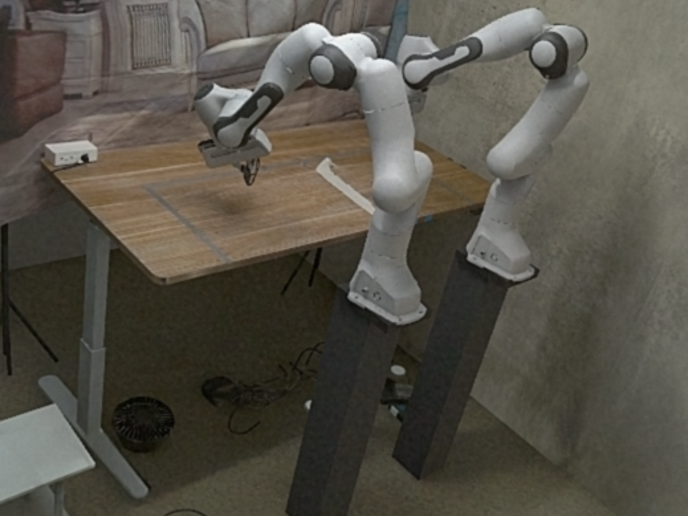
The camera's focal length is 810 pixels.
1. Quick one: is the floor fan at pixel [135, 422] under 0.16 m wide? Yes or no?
no
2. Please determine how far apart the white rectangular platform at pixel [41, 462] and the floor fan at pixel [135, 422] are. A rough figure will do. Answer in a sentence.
The real-world distance between the white rectangular platform at pixel [41, 462] and the floor fan at pixel [135, 422] is approximately 0.5 m.
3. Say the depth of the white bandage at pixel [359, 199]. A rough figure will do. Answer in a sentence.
Along the camera's viewing axis, the white bandage at pixel [359, 199] is 2.7 m out.
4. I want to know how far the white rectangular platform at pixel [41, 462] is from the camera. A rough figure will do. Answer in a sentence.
The distance from the camera to the white rectangular platform at pixel [41, 462] comes out to 2.2 m.
